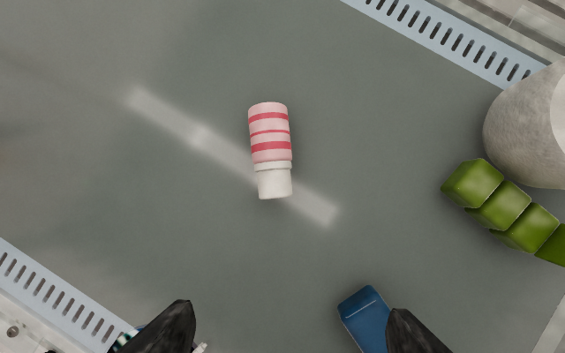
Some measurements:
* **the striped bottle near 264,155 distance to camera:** 17.4 cm
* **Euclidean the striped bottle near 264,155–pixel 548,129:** 18.0 cm
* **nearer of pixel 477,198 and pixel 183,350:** pixel 183,350
